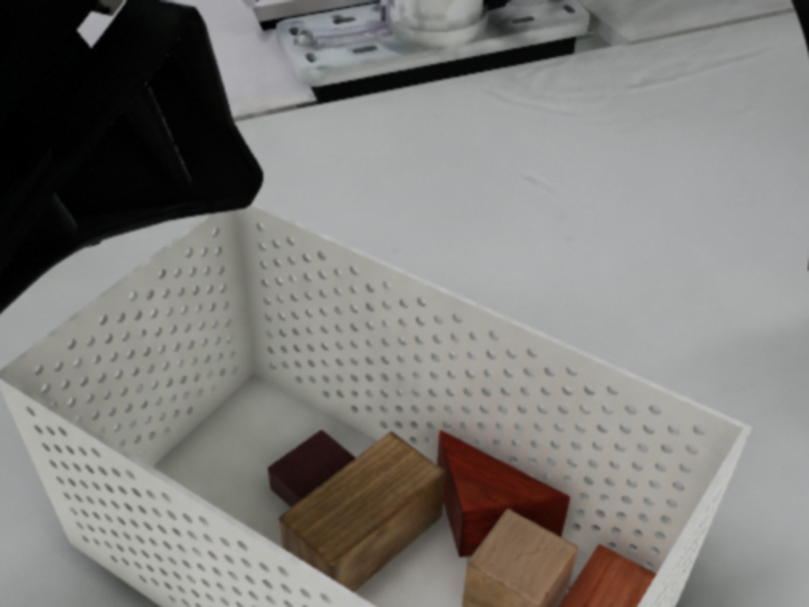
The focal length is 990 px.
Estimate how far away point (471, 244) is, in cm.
51.7
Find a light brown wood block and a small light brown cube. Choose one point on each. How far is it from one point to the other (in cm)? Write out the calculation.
Light brown wood block: pixel (344, 538), depth ≈ 35.3 cm
Small light brown cube: pixel (519, 549), depth ≈ 34.9 cm
Gap in the image plane ≈ 6.2 cm
Depth gap = 35.3 - 34.9 = 0.4 cm
Total distance = √(gap in the image plane² + depth gap²) = √(6.2² + 0.4²) = 6.2 cm
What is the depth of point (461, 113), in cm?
60.2
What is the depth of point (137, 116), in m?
0.261
